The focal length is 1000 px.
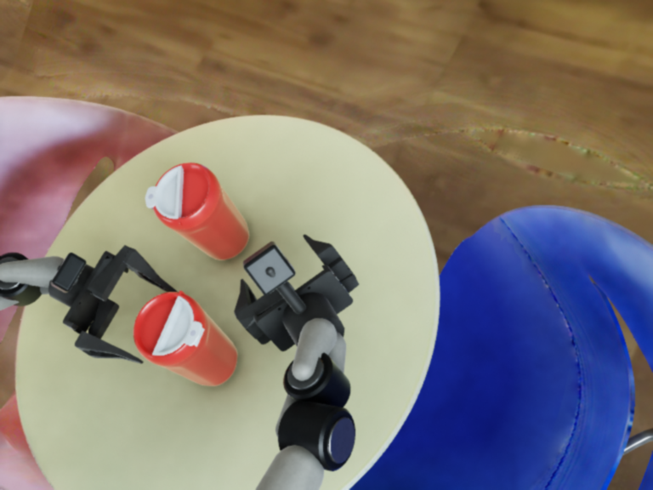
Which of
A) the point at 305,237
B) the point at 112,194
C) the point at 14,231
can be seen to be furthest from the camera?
the point at 14,231

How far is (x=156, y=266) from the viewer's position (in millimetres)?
1365

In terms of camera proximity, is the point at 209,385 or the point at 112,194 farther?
the point at 112,194

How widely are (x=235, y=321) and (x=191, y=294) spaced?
3.15 inches

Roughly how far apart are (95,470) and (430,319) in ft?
1.520

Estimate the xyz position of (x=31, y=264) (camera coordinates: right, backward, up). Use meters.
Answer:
(-0.362, -1.229, -0.024)

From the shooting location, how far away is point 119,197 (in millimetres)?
1437

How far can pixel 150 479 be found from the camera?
1.234m

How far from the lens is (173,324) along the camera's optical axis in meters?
1.151

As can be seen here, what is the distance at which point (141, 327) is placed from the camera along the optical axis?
116.8cm

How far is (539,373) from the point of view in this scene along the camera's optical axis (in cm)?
143.1

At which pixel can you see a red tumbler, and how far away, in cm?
[229, 238], 128.1 cm

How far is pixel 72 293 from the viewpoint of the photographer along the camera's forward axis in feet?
4.015

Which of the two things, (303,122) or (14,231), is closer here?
(303,122)

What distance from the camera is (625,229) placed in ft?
3.817

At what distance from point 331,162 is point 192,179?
20.4cm

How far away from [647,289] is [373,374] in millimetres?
332

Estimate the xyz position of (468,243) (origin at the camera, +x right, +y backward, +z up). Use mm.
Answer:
(208, -1478, 2)
